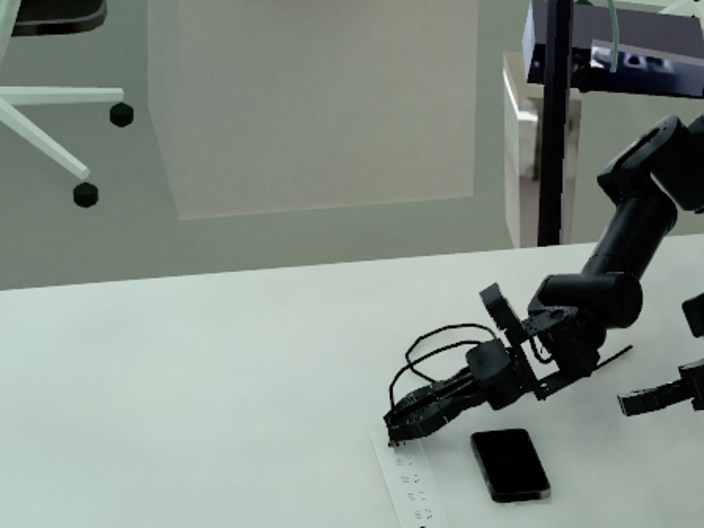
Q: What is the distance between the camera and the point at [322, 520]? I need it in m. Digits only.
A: 4.10
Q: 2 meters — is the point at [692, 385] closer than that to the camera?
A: no
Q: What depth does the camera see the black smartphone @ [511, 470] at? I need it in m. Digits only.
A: 4.17
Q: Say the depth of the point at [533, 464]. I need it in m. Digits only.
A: 4.19
